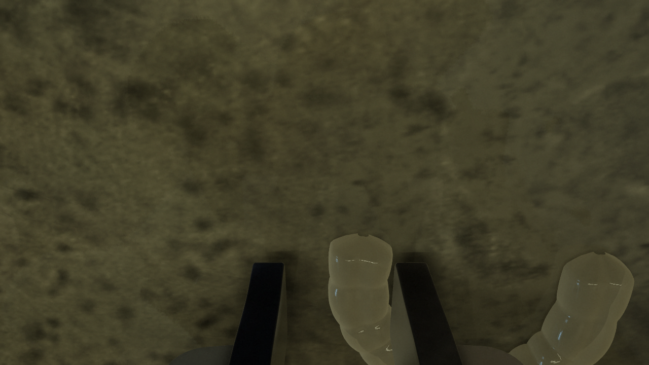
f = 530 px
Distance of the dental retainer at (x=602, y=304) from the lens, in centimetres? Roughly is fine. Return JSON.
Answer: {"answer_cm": 12}
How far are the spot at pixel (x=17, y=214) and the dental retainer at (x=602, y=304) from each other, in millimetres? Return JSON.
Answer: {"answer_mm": 140}
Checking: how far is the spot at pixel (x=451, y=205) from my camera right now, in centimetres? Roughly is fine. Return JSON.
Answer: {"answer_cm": 12}
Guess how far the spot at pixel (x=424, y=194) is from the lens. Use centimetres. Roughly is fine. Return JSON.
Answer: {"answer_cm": 12}
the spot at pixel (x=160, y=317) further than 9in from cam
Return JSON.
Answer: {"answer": false}
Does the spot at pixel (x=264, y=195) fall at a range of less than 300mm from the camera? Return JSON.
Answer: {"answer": true}
